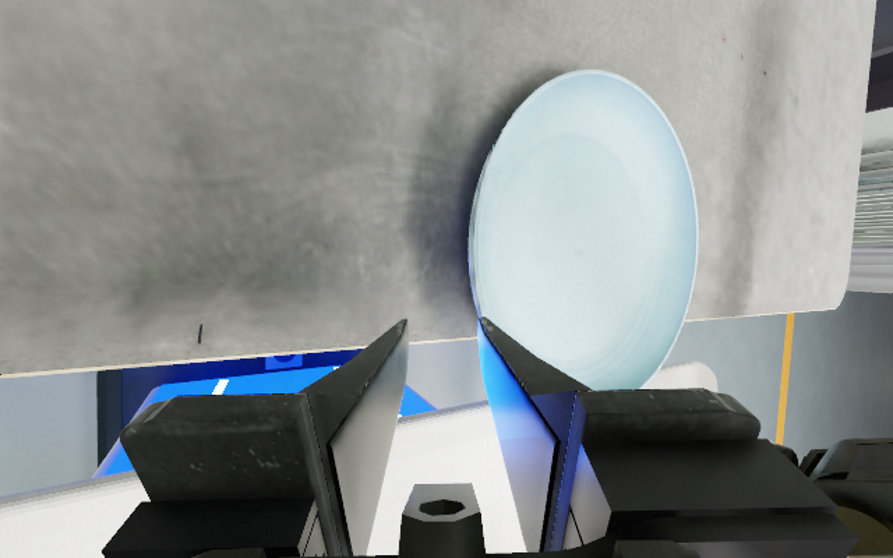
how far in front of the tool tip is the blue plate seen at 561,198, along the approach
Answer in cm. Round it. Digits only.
10

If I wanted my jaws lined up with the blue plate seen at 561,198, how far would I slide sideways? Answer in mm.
73 right

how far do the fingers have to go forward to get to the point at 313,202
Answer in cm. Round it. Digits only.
3

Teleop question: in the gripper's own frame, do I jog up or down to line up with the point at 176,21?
up

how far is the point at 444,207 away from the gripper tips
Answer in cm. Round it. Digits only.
7

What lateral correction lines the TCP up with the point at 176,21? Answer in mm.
92 left

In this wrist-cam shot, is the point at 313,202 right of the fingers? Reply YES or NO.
NO

